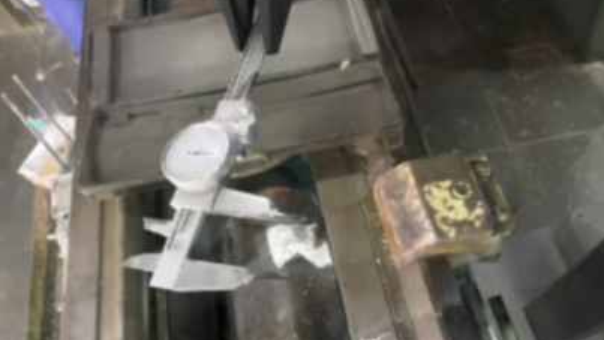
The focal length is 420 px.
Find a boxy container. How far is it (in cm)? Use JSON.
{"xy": [65, 156], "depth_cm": 76.3}
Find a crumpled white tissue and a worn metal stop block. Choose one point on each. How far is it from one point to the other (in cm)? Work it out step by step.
Crumpled white tissue: at (284, 250), depth ≈ 85.7 cm
Worn metal stop block: at (453, 225), depth ≈ 34.1 cm
Difference in the image plane ≈ 23.3 cm
Depth difference = 85.7 - 34.1 = 51.6 cm
Total distance = √(difference in the image plane² + depth difference²) = √(23.3² + 51.6²) = 56.6 cm
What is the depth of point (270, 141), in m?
0.409
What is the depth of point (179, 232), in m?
0.219
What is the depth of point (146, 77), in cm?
45.4
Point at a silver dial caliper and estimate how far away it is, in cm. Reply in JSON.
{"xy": [198, 195], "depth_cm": 22.4}
